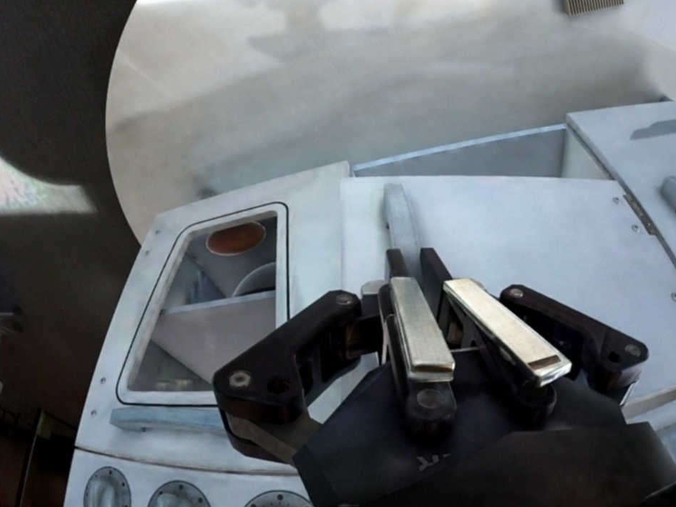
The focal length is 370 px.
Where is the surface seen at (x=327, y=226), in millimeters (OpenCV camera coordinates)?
(-9, -23, 321)

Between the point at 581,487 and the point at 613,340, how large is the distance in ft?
0.27

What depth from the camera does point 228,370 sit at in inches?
3.50

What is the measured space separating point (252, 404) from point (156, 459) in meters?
0.21

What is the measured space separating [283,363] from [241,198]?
1.069 feet

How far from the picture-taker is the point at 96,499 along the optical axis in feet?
0.63

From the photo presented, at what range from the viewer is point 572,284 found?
18.8 centimetres

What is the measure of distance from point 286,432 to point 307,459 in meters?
0.01

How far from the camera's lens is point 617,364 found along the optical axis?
0.266 feet

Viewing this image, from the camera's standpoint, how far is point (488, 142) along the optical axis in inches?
13.70

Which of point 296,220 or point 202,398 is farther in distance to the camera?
point 296,220

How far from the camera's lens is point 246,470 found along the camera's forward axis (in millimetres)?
201

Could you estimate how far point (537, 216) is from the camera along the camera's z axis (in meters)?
0.23

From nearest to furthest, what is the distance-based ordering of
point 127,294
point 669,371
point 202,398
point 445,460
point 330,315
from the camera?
point 445,460, point 330,315, point 669,371, point 202,398, point 127,294

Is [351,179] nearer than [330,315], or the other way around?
[330,315]

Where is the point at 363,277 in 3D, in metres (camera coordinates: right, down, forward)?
(0.014, 0.013, 0.202)

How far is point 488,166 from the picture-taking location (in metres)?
0.37

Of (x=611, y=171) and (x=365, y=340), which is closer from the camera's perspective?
(x=365, y=340)

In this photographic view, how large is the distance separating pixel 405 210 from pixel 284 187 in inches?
8.30

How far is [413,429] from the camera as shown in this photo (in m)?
0.07

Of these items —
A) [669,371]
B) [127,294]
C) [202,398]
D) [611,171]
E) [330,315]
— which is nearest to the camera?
[330,315]

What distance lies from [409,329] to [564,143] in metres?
0.37

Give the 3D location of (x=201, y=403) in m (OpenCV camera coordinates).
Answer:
(-0.098, 0.108, 0.240)
